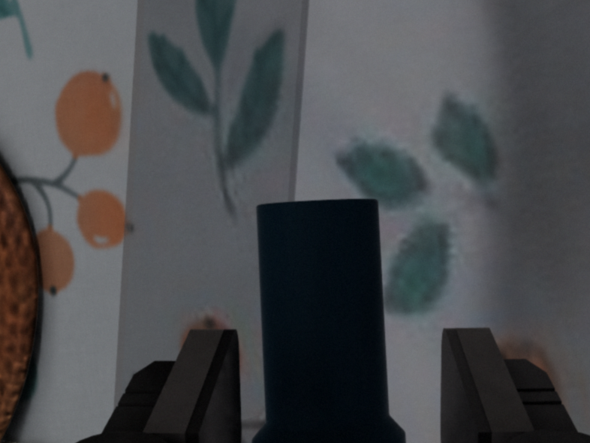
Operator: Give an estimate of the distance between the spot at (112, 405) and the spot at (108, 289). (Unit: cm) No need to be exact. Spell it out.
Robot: Four centimetres.
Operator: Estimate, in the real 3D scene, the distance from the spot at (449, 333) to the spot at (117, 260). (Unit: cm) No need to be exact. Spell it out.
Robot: Nineteen centimetres.
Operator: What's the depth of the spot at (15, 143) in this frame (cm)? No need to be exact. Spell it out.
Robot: Thirty-five centimetres.
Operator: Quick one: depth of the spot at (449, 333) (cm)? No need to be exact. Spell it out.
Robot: Fifteen centimetres.
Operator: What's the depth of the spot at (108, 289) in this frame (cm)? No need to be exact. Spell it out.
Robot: Thirty-three centimetres.
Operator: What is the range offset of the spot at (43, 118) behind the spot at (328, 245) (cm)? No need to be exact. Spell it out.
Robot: Seventeen centimetres.
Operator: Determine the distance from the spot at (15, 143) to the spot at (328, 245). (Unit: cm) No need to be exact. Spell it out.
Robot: Twenty-one centimetres.
